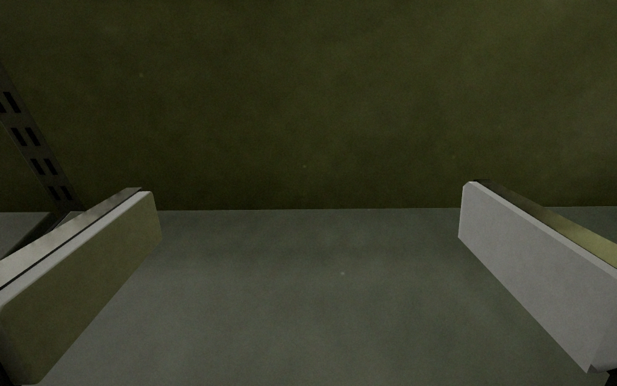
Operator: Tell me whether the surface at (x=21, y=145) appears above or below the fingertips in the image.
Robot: Above
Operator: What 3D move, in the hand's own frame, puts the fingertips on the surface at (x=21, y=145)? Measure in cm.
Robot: Left: 20.8 centimetres, down: 1.4 centimetres, forward: 14.7 centimetres
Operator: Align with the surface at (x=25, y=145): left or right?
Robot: Left
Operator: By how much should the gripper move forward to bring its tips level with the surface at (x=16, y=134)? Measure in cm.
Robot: Roughly 14.5 centimetres
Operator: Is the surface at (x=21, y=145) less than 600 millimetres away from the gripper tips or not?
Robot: Yes
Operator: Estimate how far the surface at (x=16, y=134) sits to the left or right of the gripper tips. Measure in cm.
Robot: Left: 20.7 centimetres
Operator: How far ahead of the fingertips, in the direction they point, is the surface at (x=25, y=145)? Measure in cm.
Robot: Roughly 14.8 centimetres
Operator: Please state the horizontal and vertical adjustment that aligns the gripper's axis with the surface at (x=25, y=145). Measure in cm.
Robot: Left: 20.5 centimetres, down: 1.5 centimetres
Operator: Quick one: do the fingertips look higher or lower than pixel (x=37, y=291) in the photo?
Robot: Higher
